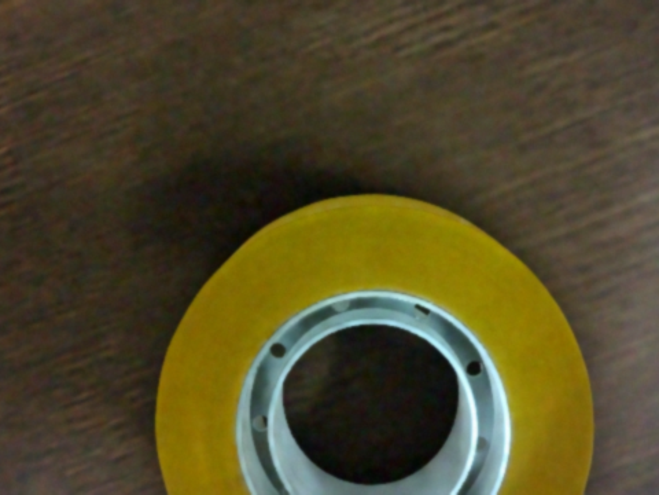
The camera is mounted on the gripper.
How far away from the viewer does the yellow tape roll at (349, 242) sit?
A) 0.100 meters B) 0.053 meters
A

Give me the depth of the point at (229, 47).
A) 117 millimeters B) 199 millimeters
A

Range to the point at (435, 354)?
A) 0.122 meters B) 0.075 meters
A

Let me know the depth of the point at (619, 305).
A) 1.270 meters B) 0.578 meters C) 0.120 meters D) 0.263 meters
C

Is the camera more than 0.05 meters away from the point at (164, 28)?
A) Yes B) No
A

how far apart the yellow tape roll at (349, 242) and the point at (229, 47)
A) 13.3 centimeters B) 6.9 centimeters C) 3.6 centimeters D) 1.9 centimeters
C

